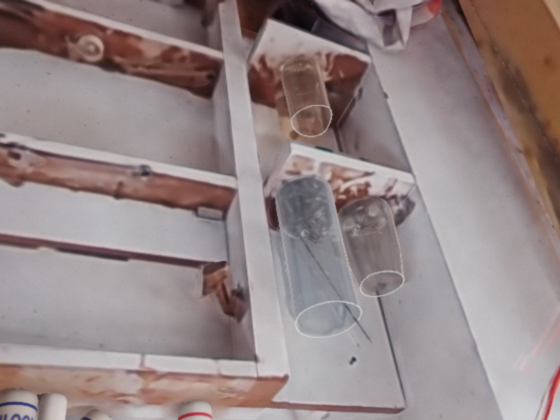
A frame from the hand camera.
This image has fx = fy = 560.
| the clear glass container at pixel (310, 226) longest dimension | 218 mm. |
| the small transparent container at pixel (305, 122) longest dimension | 138 mm. |
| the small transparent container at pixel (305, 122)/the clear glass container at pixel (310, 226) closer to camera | The clear glass container. |
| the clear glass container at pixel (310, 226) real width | 77 mm. |
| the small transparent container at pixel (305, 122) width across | 65 mm. |
